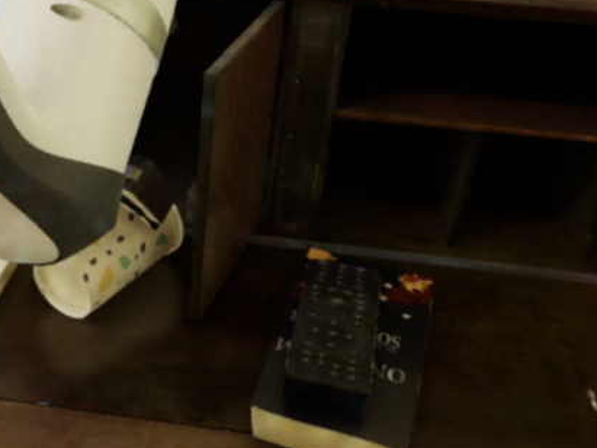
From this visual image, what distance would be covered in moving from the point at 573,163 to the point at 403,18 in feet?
0.748

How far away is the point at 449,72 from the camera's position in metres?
0.821

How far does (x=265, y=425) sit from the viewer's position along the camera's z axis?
0.600 m

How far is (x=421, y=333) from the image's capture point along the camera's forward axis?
0.678 m

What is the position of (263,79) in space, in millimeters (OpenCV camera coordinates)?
(-30, -117, 678)

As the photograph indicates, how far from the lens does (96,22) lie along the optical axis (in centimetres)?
37.6

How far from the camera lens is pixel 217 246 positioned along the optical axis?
26.78 inches

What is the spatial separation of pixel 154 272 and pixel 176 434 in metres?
0.176

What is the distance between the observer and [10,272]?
70.5cm

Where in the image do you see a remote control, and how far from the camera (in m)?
(324, 358), 0.607 m

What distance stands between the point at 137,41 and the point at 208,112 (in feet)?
0.602

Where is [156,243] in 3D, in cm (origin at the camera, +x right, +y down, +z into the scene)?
(-12.0, 1.6, 69.8)

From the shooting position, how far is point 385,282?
722mm

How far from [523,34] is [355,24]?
173mm

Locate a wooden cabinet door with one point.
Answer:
(234, 147)

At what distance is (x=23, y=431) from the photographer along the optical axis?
23.09 inches
